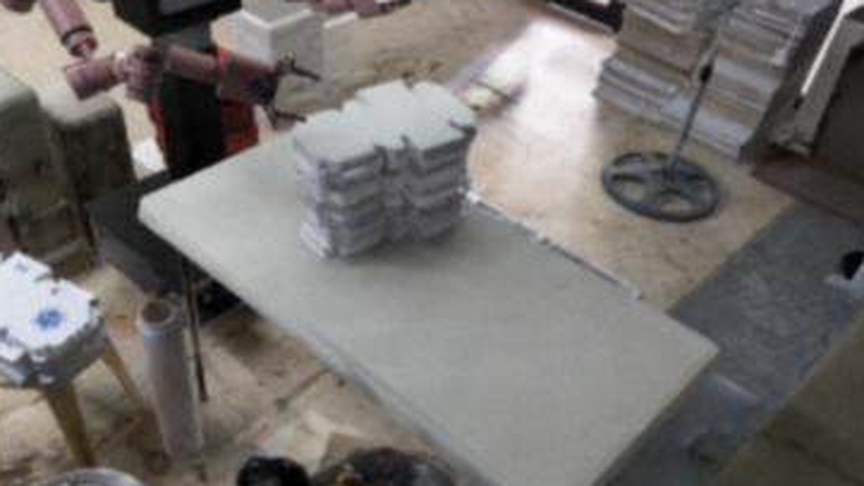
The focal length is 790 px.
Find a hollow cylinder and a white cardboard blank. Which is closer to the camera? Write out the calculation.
Hollow cylinder: pixel (183, 424), depth: about 217.9 cm
White cardboard blank: pixel (345, 137), depth: about 165.1 cm
Comparison: 165.1 < 217.9
Closer: white cardboard blank
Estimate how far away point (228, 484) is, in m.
2.224
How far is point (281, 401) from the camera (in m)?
2.449
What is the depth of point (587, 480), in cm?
140.8
